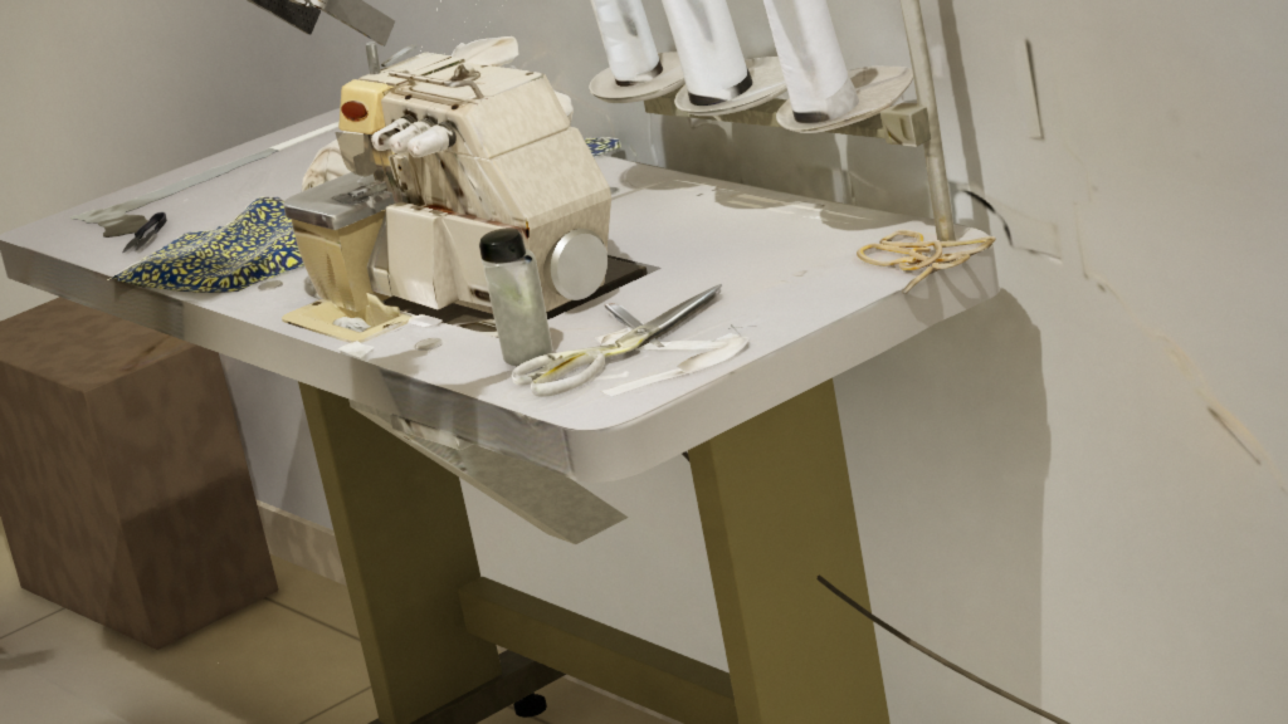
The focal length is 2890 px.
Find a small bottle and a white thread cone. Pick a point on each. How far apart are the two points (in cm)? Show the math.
Small bottle: pixel (517, 346), depth ≈ 253.1 cm
White thread cone: pixel (703, 42), depth ≈ 271.7 cm
Difference in the image plane ≈ 33.3 cm
Depth difference = 271.7 - 253.1 = 18.6 cm
Total distance = √(difference in the image plane² + depth difference²) = √(33.3² + 18.6²) = 38.1 cm
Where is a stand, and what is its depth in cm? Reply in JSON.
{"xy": [879, 83], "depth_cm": 267.6}
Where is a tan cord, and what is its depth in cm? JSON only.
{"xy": [936, 258], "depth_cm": 257.7}
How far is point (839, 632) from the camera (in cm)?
283.6
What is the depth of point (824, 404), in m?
2.767
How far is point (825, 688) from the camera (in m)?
2.837
